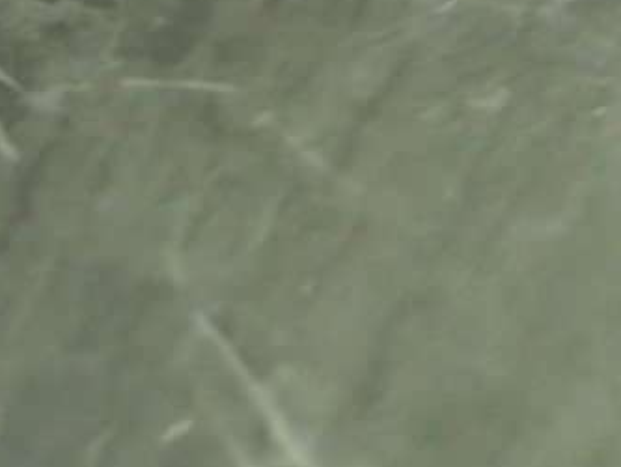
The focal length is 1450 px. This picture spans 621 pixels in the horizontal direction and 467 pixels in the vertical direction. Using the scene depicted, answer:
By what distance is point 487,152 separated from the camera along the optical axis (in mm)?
190

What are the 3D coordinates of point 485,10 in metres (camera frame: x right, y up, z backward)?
(0.025, 0.032, -0.210)

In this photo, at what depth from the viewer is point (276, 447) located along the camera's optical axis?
0.168m

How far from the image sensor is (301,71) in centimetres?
21.3

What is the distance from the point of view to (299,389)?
0.173m

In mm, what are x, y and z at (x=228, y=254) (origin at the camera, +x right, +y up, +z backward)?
(-11, -3, -192)

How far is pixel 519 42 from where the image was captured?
20.3cm

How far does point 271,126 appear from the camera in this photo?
20.7cm

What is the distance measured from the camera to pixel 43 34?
0.240 metres

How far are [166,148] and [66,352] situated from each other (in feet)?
0.118

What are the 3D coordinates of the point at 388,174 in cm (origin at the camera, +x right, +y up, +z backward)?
(1.0, 0.8, -19.3)

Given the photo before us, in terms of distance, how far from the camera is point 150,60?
0.226m

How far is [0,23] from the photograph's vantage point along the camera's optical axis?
24.6 centimetres
